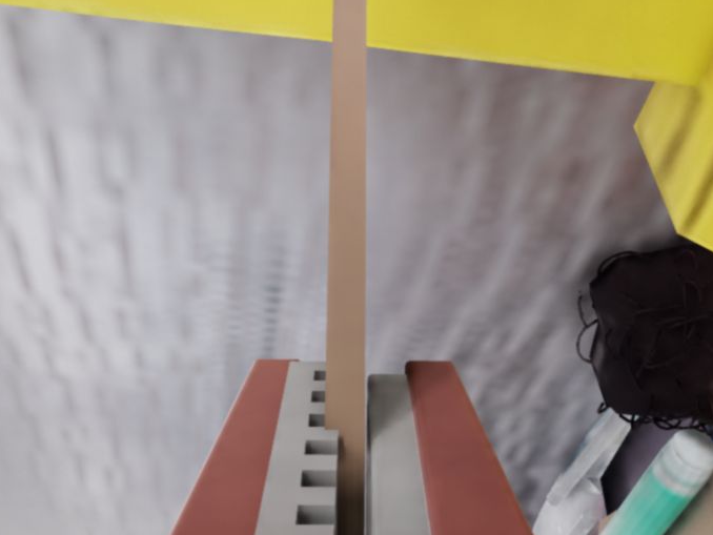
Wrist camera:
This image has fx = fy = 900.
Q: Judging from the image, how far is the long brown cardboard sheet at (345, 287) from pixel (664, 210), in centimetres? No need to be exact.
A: 39 centimetres
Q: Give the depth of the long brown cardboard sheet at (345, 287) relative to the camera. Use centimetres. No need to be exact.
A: 6 centimetres
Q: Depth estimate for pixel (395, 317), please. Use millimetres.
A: 507 millimetres
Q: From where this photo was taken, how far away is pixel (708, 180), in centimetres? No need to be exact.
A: 28 centimetres
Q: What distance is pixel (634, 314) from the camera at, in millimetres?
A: 430 millimetres
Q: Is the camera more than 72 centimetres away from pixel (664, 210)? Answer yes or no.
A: no
